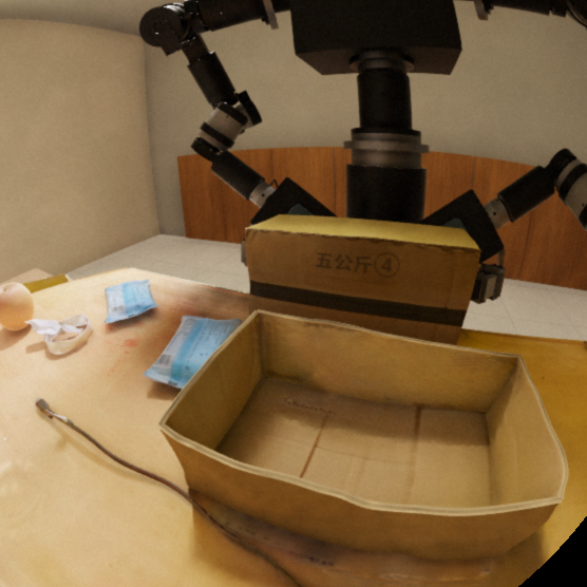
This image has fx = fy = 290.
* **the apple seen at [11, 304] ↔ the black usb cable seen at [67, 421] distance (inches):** 9.4
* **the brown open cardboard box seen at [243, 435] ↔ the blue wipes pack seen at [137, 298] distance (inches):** 10.9
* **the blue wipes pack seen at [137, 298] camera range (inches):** 15.2
